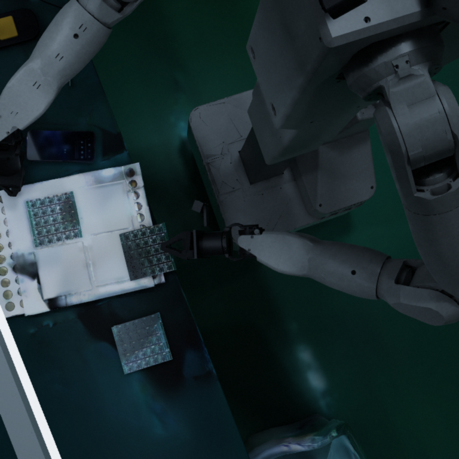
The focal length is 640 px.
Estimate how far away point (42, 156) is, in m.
1.567
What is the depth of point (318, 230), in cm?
242.3
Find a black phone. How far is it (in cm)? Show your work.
Location: (40, 142)
Edge pixels: (26, 145), (94, 147)
Size in pixels = √((94 − 26)² + (147 − 145)²) = 68 px
Physical size ≈ 16.4 cm
Depth = focal length × physical size ÷ size in pixels = 640 × 16.4 ÷ 68 = 154.4 cm
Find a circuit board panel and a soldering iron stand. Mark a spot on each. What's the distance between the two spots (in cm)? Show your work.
Circuit board panel: pixel (153, 261), depth ≈ 154.7 cm
Soldering iron stand: pixel (20, 30), depth ≈ 159.6 cm
Offset across the image ≈ 65.9 cm
Depth offset = 159.6 − 154.7 = 4.9 cm
Total distance = √(offset across the image² + depth offset²) = √(65.9² + 4.9²) = 66.1 cm
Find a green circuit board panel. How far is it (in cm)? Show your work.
Location: (51, 229)
Edge pixels: (30, 224), (78, 214)
Size in pixels = √((78 − 30)² + (224 − 214)²) = 49 px
Physical size ≈ 11.4 cm
Depth = focal length × physical size ÷ size in pixels = 640 × 11.4 ÷ 49 = 148.9 cm
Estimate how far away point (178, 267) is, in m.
2.357
